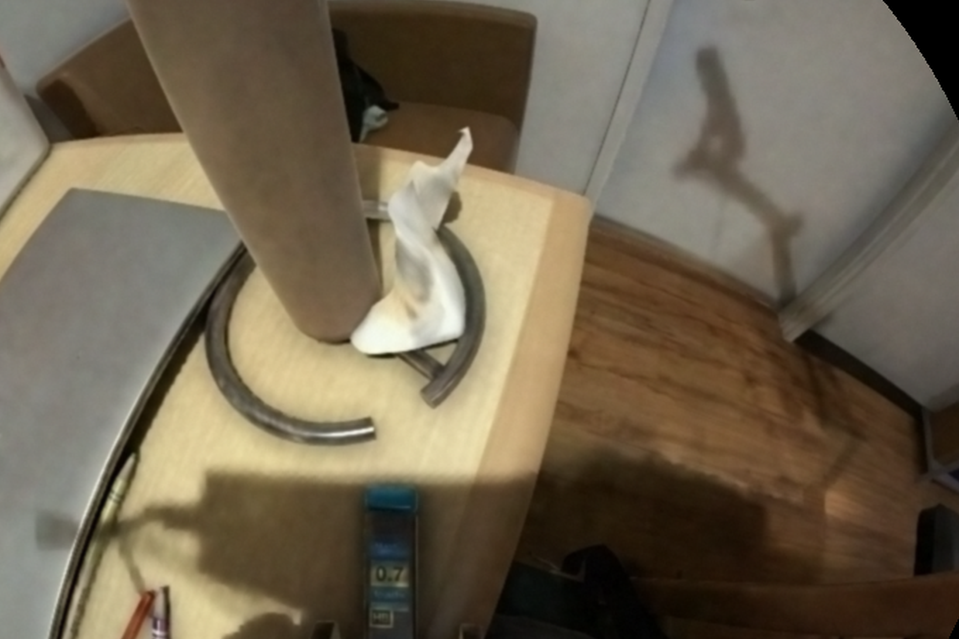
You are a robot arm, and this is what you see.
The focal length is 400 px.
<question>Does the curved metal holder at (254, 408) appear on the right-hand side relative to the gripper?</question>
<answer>No.</answer>
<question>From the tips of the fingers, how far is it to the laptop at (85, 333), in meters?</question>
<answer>0.208 meters.</answer>
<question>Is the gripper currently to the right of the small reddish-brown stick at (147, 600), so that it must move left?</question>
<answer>Yes.</answer>
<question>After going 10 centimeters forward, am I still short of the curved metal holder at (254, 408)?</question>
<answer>No.</answer>
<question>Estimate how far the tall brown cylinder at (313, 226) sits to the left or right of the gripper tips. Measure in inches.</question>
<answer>0.9 inches to the left.</answer>
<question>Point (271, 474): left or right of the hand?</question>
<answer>Left.</answer>
